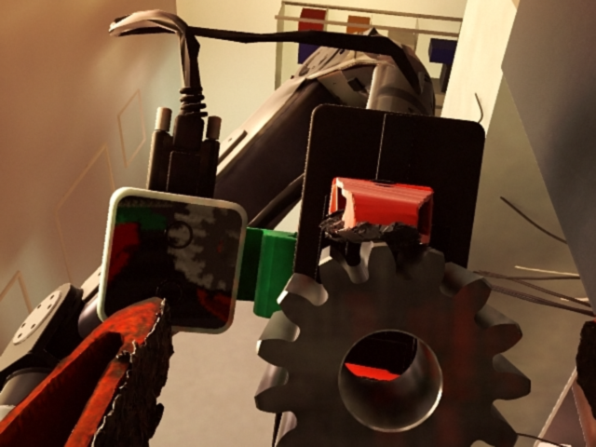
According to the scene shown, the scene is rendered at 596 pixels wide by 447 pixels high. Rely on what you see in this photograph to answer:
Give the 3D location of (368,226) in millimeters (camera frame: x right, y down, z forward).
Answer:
(11, 1, 94)

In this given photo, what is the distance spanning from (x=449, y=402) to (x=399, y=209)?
0.031 meters

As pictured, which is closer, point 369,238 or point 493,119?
point 369,238

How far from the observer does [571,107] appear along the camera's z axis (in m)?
0.597

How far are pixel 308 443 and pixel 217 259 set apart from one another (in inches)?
3.95

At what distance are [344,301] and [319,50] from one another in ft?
1.702

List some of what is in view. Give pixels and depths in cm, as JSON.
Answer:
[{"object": "metal gear", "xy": [444, 357], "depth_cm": 9.0}]

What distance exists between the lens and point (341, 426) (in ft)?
0.299

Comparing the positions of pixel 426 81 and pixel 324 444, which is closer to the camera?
pixel 324 444

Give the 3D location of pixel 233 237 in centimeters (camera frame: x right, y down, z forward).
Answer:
(-2.0, 0.5, 18.6)

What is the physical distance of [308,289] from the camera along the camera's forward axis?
0.101 meters

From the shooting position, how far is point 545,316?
4.999ft

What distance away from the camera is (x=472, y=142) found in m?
0.169

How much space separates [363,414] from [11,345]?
509 mm

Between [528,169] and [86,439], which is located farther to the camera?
[528,169]

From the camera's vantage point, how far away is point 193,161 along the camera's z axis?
0.195 metres

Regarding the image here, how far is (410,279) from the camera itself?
0.090m

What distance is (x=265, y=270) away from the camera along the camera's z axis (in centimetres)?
19.0
